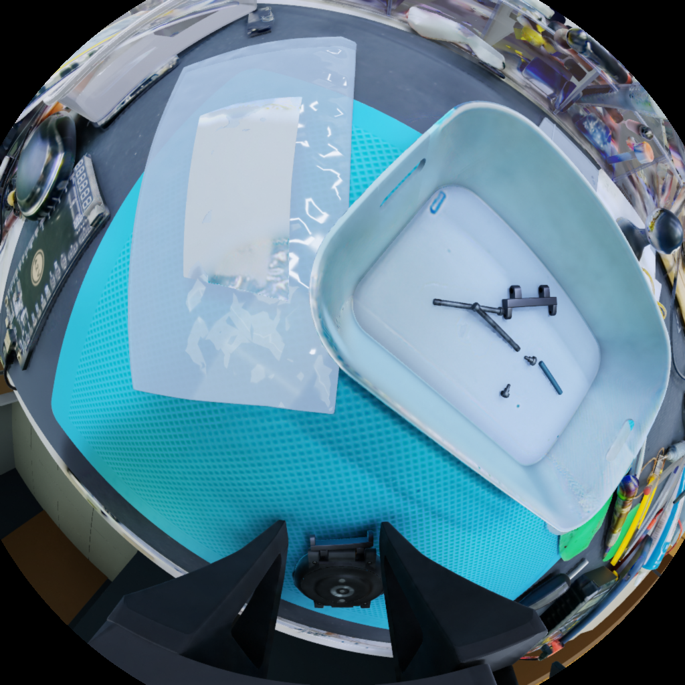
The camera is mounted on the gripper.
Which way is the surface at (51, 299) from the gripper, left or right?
left
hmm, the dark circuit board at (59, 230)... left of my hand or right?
left
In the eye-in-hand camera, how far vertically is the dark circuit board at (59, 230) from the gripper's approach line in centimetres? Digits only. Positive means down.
-14.6
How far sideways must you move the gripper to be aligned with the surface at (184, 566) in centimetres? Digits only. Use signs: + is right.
-9.5
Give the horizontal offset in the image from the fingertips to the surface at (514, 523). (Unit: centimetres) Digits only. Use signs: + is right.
9.5
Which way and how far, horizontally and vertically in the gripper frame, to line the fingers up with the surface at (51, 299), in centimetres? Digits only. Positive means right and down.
-16.7, -10.4
